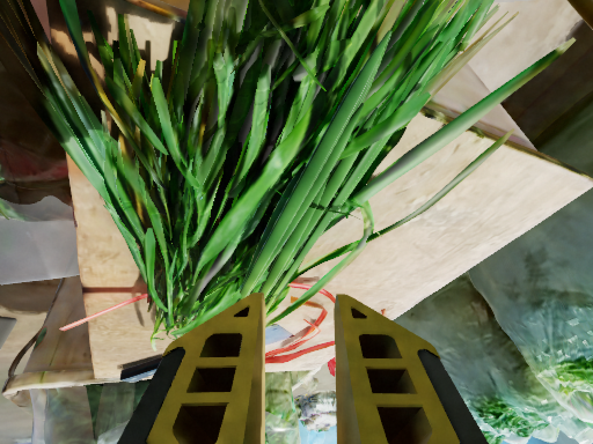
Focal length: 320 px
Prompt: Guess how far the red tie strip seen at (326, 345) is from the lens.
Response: Roughly 21.5 in from the viewpoint.

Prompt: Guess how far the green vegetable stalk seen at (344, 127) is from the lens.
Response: Roughly 5.5 in from the viewpoint.

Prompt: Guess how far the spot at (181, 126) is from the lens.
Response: Roughly 6.9 in from the viewpoint.

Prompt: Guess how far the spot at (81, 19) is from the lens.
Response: Roughly 5.5 in from the viewpoint.

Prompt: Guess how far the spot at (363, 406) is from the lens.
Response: Roughly 2.9 in from the viewpoint.

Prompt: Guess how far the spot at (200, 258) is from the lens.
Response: Roughly 7.6 in from the viewpoint.

